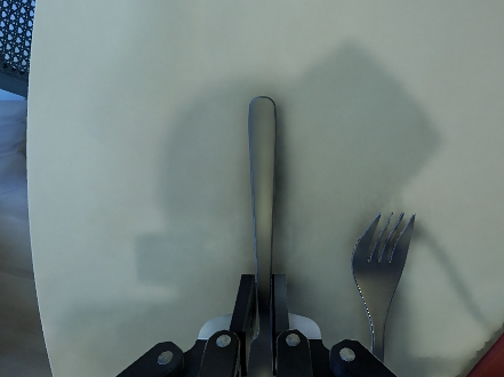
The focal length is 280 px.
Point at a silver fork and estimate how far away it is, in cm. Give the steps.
Position in the image: (380, 293)
Endpoints: (353, 278), (396, 287)
Size in the image = √((396 − 353)² + (287 − 278)²) = 44 px
True size ≈ 2.3 cm
Depth = focal length × true size / size in the image = 280 × 2.3 / 44 = 14.6 cm
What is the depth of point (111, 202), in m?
0.145
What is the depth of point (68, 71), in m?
0.132
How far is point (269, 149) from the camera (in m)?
0.133
